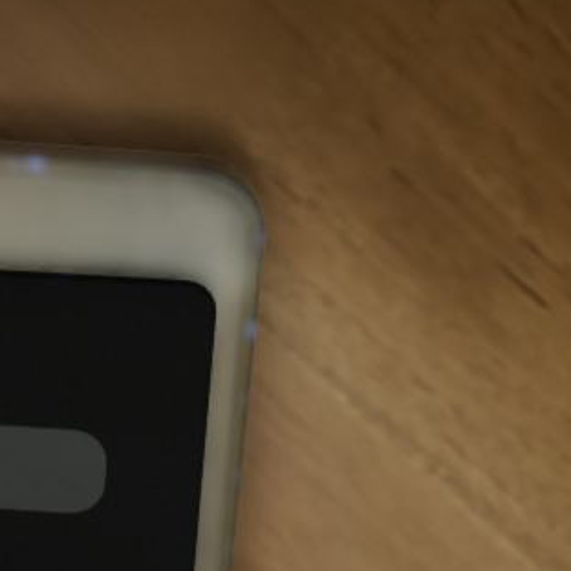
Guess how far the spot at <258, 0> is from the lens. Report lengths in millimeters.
203 mm or so.
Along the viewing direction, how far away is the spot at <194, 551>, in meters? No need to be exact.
It's 0.22 m away.
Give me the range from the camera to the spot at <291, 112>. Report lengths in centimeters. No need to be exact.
It's 21 cm away.
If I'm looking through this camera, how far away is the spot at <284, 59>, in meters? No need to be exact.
I'd estimate 0.21 m.
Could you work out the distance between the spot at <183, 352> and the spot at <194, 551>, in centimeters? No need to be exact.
The distance is about 4 cm.
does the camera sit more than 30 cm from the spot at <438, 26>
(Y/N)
N
